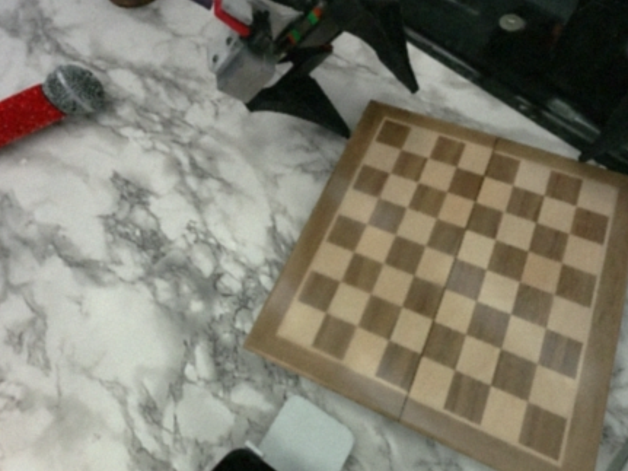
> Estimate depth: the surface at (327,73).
44.7 cm
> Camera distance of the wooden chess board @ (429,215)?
32.5 cm
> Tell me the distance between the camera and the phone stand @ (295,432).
29.5 cm
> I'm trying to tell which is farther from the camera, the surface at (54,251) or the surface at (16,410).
the surface at (54,251)
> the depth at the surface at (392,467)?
27.9 cm
